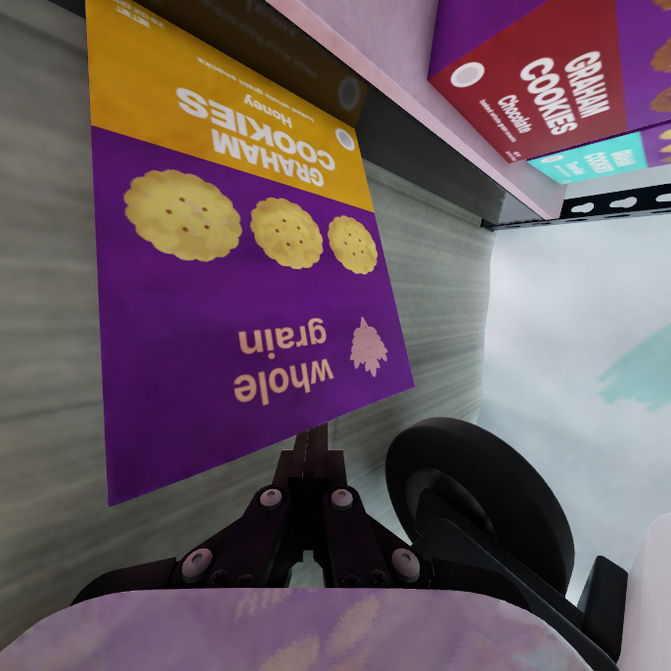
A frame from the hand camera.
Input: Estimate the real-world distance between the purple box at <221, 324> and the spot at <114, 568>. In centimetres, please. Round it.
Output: Approximately 23 centimetres.
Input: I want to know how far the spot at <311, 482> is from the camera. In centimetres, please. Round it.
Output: 8 centimetres.
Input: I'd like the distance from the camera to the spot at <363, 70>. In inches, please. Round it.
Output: That's 5 inches.
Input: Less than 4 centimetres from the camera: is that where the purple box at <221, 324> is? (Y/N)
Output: N
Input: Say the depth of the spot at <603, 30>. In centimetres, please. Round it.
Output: Somewhere near 10 centimetres.
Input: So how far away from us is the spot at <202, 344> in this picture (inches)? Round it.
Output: The camera is 3 inches from the spot at <202, 344>.
